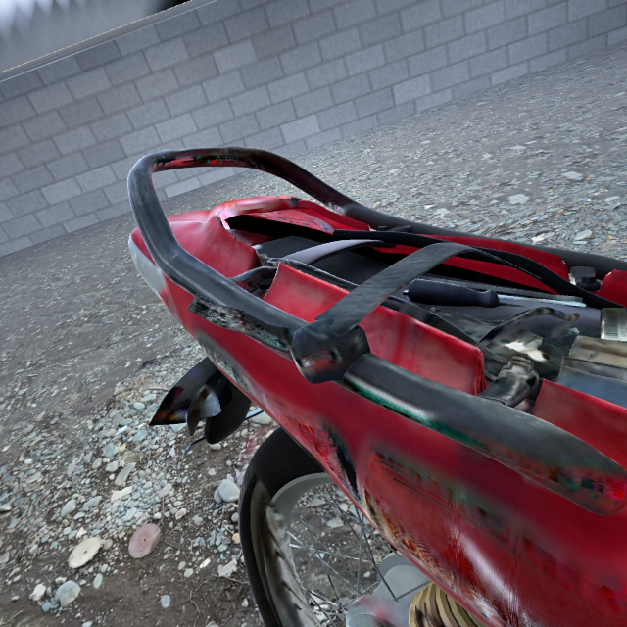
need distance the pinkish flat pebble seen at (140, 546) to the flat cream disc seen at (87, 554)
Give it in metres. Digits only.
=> 0.137
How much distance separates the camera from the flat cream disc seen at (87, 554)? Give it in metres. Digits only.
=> 1.036
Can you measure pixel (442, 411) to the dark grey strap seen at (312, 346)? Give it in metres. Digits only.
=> 0.067
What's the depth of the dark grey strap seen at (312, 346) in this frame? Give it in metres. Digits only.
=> 0.212
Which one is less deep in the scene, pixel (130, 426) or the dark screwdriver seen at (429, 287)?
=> dark screwdriver seen at (429, 287)
